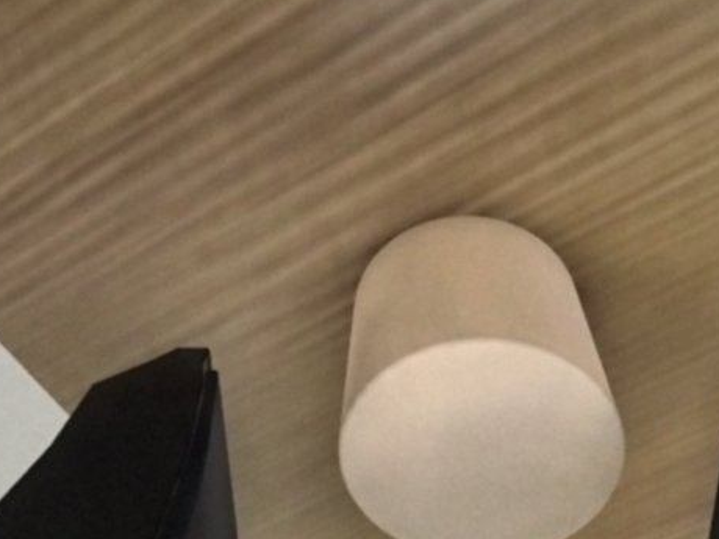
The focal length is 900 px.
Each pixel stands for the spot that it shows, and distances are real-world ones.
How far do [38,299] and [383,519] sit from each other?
0.183 feet

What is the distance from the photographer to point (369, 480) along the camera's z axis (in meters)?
0.09

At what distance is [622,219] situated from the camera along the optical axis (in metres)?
0.11

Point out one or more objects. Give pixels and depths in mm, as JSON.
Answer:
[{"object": "wooden cylinder", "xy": [491, 441], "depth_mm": 90}]

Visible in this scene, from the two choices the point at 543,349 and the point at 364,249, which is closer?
the point at 543,349

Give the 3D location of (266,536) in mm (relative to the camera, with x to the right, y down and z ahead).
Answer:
(-14, 40, 137)

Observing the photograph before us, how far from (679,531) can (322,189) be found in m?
0.08

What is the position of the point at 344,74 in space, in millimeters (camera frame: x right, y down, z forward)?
(-2, -23, 105)

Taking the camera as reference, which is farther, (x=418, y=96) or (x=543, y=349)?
(x=418, y=96)

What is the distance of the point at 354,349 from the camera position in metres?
0.10

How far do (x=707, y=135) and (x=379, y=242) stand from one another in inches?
1.65

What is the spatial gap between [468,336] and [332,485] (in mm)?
55

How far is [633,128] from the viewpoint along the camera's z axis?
0.11 metres

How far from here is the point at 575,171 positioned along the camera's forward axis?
109 millimetres

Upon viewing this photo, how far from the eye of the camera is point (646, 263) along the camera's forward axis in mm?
114

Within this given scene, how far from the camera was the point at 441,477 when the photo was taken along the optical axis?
0.303ft

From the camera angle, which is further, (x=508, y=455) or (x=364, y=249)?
(x=364, y=249)

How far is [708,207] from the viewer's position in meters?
0.11
